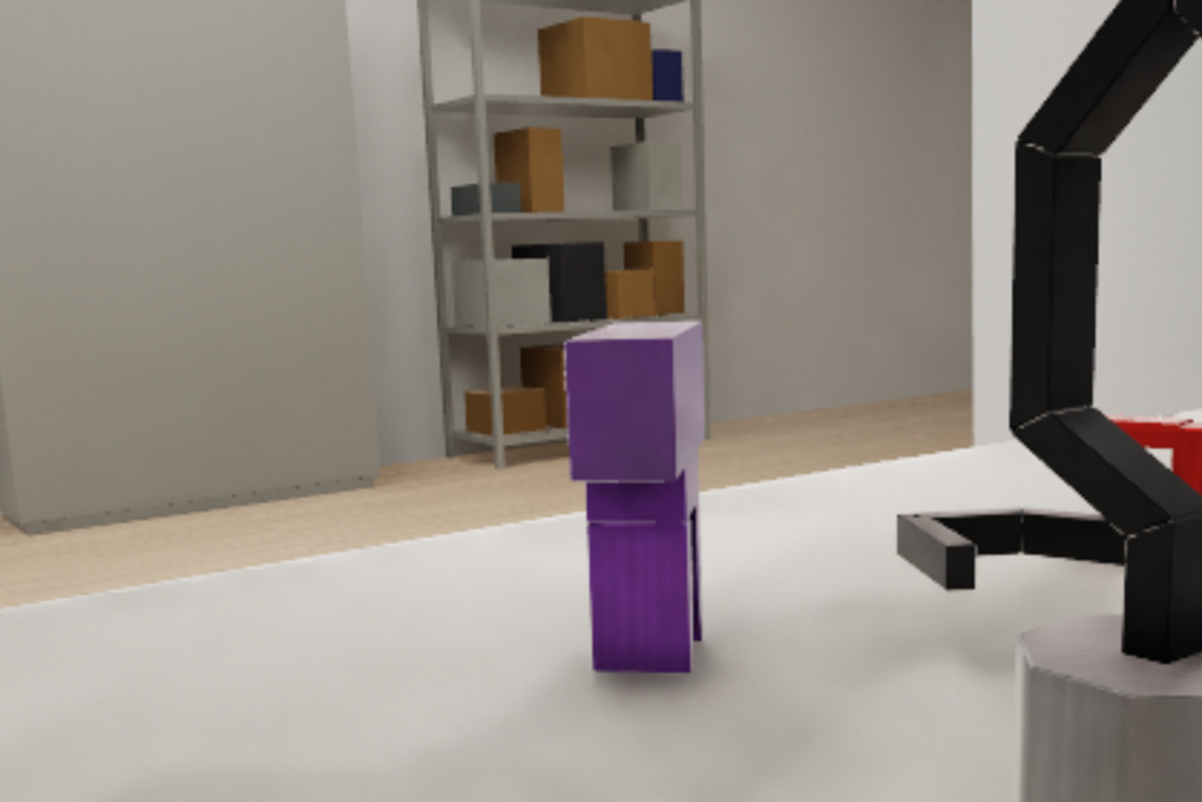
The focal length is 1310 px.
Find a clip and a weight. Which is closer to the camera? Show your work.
Clip: pixel (642, 576), depth: about 16.8 cm
Weight: pixel (1137, 786), depth: about 9.2 cm
Compare the depths: 9.2 < 16.8
Closer: weight
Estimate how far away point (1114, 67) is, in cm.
9.4
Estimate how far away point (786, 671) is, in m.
0.17
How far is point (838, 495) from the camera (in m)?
0.29
